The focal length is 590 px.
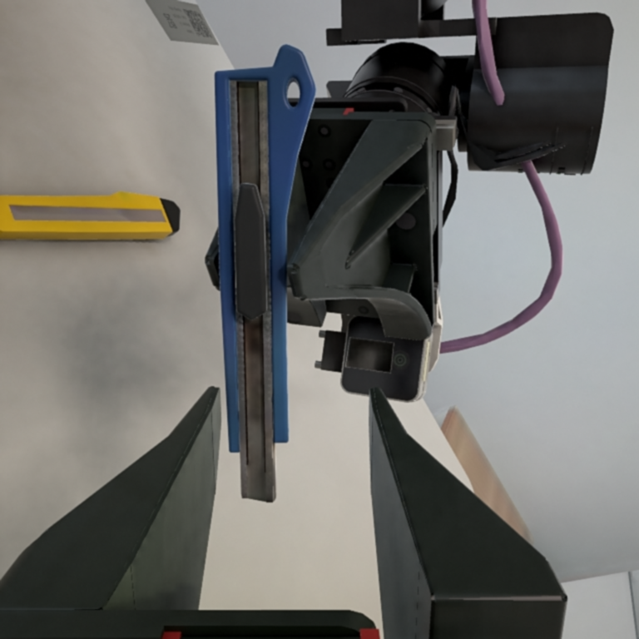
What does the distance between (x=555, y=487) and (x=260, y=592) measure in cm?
125.1

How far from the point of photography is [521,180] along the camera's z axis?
4.028 feet

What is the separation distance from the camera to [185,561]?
0.13 m

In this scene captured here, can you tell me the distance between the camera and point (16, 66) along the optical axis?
0.40m

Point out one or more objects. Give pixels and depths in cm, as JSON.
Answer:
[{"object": "yellow utility knife", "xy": [76, 223], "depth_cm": 36.5}, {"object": "blue utility knife", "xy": [250, 153], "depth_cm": 15.7}]

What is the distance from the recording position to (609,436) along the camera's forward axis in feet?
4.43

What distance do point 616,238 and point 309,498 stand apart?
1.01 meters

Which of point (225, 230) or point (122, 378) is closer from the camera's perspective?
point (225, 230)

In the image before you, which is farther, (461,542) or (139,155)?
(139,155)

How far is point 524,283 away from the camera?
1299 millimetres

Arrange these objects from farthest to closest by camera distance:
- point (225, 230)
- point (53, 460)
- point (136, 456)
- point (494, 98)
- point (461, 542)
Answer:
1. point (136, 456)
2. point (53, 460)
3. point (494, 98)
4. point (225, 230)
5. point (461, 542)

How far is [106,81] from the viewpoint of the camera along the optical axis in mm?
469

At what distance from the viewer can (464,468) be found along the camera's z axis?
4.374 ft

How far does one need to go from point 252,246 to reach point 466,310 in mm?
1267

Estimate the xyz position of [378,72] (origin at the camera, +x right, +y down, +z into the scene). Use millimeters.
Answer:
(29, -120, 285)

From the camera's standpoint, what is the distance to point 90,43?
47.1 cm

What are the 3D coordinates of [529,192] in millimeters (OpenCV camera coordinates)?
(440, -266, 1230)

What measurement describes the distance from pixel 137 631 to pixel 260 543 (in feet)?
1.12
